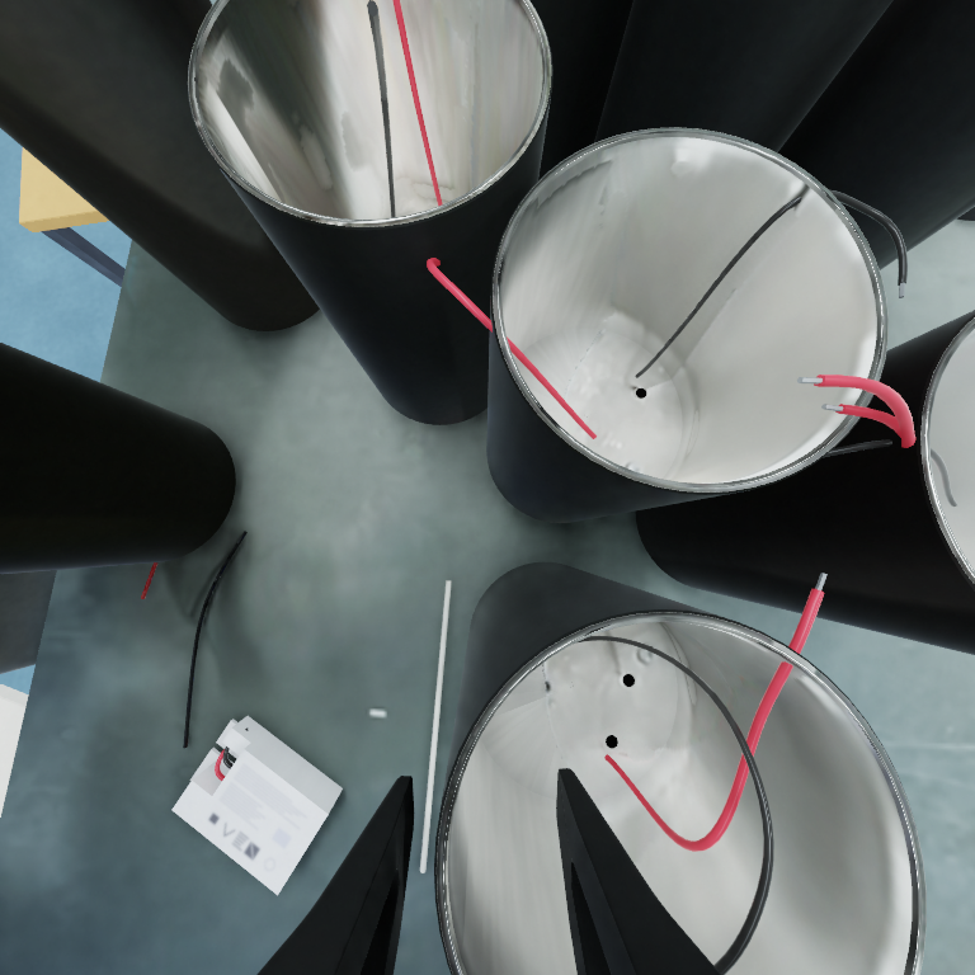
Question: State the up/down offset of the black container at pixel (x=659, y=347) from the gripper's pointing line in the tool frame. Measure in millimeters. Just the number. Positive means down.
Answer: -118

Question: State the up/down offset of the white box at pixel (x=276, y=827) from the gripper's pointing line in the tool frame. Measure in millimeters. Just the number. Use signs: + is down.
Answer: 125

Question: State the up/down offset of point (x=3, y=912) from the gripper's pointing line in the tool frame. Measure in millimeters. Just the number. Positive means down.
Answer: 184

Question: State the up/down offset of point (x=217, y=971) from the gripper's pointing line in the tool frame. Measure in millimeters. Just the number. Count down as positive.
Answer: 212

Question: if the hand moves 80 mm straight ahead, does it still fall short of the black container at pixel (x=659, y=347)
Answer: yep

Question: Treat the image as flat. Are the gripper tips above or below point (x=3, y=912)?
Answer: above

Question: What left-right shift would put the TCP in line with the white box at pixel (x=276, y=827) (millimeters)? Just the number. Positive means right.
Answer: -111

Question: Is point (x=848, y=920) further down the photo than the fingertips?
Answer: yep

